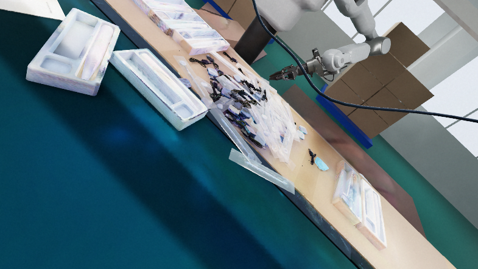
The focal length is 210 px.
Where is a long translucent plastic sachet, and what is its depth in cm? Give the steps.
Pixel: (232, 132)
Edges: (218, 115), (255, 162)
Size in the image = √((255 - 218)² + (162 - 115)²) = 60 px
True size ≈ 18.2 cm
Distance = focal length · true size / size in the image = 210 · 18.2 / 60 = 63.7 cm
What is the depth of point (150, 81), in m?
0.595
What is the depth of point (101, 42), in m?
0.537
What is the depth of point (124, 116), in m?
0.481
